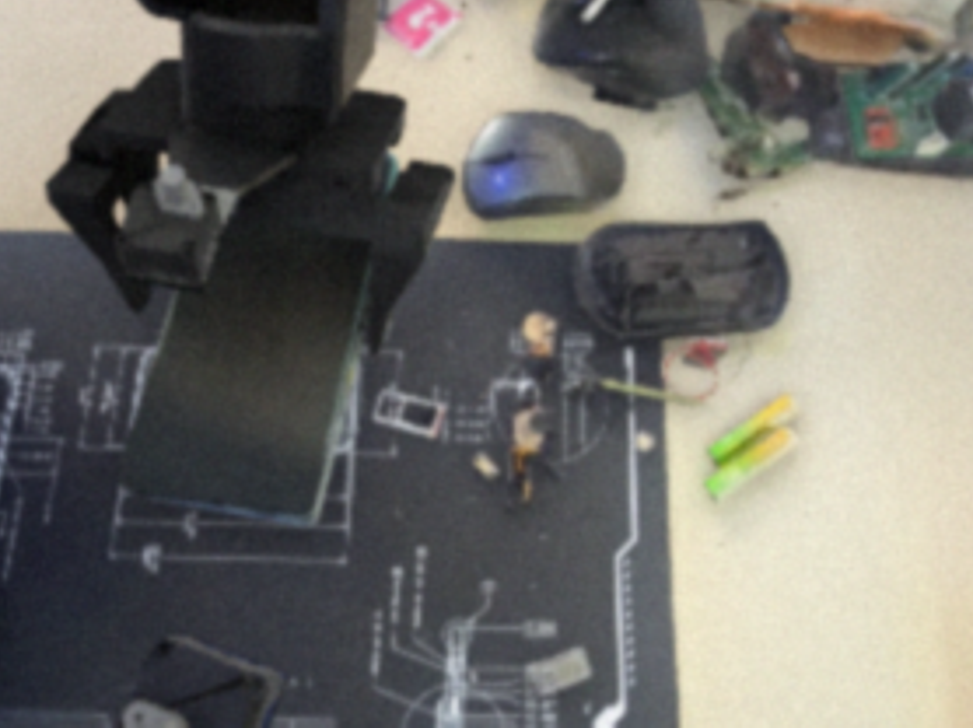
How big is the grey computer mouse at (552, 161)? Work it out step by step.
Actual size: about 7.6 cm
Edges: (462, 170), (626, 155)
Size in pixels = sqrt((626 - 462)^2 + (170 - 155)^2) = 165 px
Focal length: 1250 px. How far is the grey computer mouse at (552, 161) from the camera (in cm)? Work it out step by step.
Depth = focal length * actual size / size in pixels = 1250 * 7.6 / 165 = 57.6 cm
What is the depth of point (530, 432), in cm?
53.1
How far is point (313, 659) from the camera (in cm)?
49.4
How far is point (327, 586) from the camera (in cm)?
50.6
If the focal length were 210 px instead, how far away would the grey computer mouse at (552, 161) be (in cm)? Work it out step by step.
Depth = focal length * actual size / size in pixels = 210 * 7.6 / 165 = 9.7 cm
